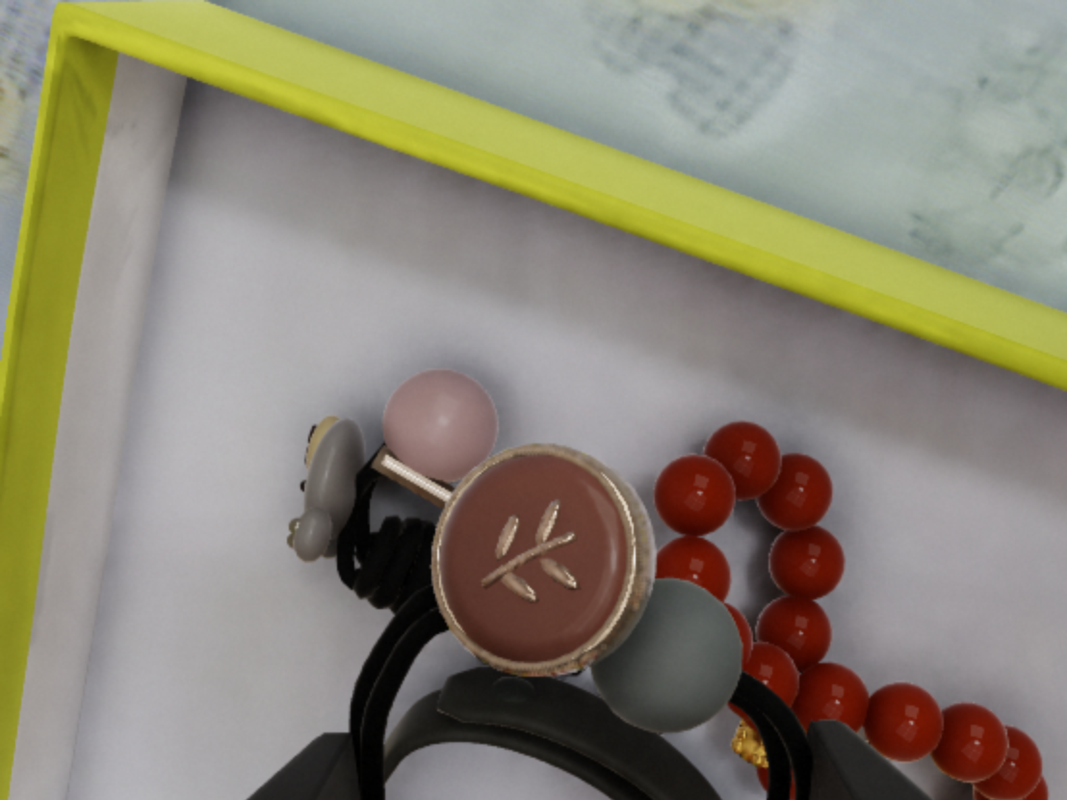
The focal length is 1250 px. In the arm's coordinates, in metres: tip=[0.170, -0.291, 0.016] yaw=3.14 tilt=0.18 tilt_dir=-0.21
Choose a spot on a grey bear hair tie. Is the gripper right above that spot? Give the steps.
Grey bear hair tie: pixel (426, 407)
Going straight down, the gripper lands at: (668, 451)
Offset right in the image ≈ -0.031 m
Offset up in the image ≈ 0.011 m
Image right, in the arm's axes = (cos(yaw), sin(yaw)) = (cos(3.14), sin(3.14)) = (-1.000, 0.002)
Image up, in the arm's axes = (-sin(yaw), cos(yaw)) = (-0.002, -1.000)
Move = offset right × image right + offset up × image up = -0.031 × (-1.000, 0.002) + 0.011 × (-0.002, -1.000) = (0.031, -0.011) m
Goal = tip + move = (0.170, -0.291) + (0.031, -0.011) = (0.201, -0.302) m
Distance to move = √(0.031² + (-0.011)²) = 0.033 m
Lined up (within 0.02 m)? 0.033 ≥ 0.02, so no
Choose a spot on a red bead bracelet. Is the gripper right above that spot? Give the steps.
Red bead bracelet: pixel (786, 484)
Going straight down, the gripper lands at: (668, 451)
Offset right in the image ≈ 0.017 m
Offset up in the image ≈ 0.001 m
Image right, in the arm's axes = (cos(yaw), sin(yaw)) = (cos(3.14), sin(3.14)) = (-1.000, 0.002)
Image up, in the arm's axes = (-sin(yaw), cos(yaw)) = (-0.002, -1.000)
Move = offset right × image right + offset up × image up = 0.017 × (-1.000, 0.002) + 0.001 × (-0.002, -1.000) = (-0.017, -0.001) m
Goal = tip + move = (0.170, -0.291) + (-0.017, -0.001) = (0.153, -0.292) m
Distance to move = √((-0.017)² + (-0.001)²) = 0.017 m
Lined up (within 0.02 m)? 0.017 < 0.02, so yes
